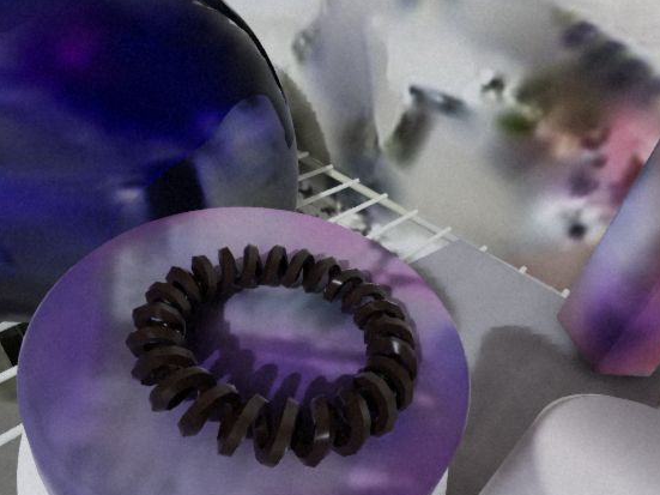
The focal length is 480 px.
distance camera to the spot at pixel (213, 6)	23 centimeters.
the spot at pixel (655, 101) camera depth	23 centimeters.
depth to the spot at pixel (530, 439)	8 centimeters.
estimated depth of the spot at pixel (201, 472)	7 centimeters.
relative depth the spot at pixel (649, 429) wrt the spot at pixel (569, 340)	-16 centimeters.
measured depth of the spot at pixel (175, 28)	19 centimeters.
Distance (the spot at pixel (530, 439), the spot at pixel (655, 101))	21 centimeters.
